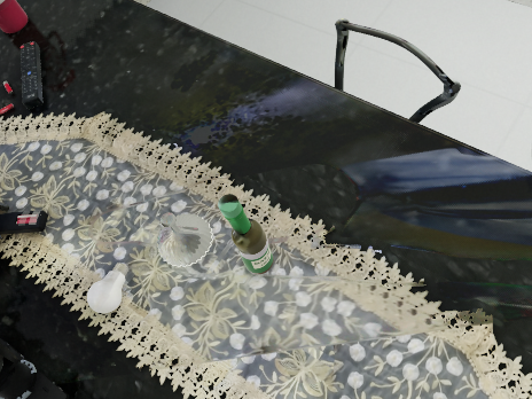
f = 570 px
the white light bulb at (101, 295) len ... 8.5 centimetres
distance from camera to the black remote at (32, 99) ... 133.9 centimetres
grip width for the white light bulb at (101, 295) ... 5.0 centimetres
